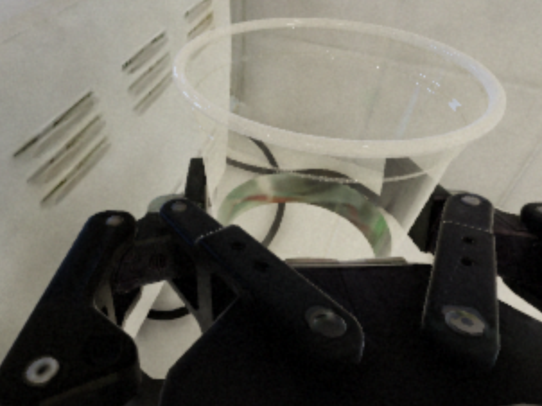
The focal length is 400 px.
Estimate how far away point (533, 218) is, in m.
0.11
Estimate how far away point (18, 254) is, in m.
0.12
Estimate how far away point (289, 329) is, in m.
0.07
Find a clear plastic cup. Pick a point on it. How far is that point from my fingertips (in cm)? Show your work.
Where the fingertips would meet: at (293, 167), depth ~ 17.2 cm
Clear plastic cup: at (286, 105), depth ~ 16.5 cm
Forward = object depth - fingertip depth = 16.5 - 17.2 = -0.7 cm
Right of the fingertips ~ -0.4 cm
Down from the fingertips ~ -2.6 cm
Straight-line distance = sqrt(forward**2 + right**2 + down**2) = sqrt((-0.7)**2 + (-0.4)**2 + (-2.6)**2) = 2.7 cm
